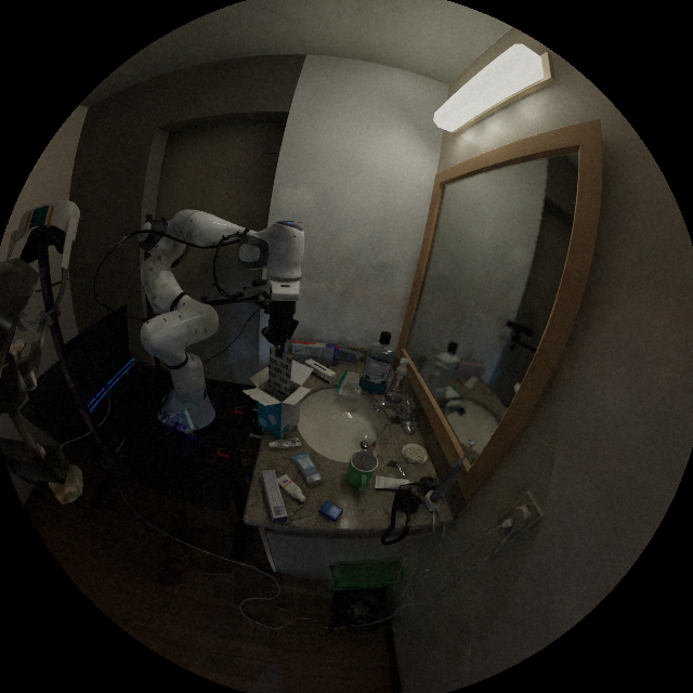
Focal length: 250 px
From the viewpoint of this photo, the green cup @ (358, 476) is 58.2 cm away.
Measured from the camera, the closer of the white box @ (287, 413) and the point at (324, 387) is the white box @ (287, 413).
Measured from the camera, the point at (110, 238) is 87.6 cm away.
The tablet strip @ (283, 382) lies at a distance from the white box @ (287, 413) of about 9.3 cm.
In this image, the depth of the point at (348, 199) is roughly 96.6 cm.
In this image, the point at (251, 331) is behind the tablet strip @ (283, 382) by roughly 65.5 cm.
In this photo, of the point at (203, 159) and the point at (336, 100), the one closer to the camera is the point at (336, 100).
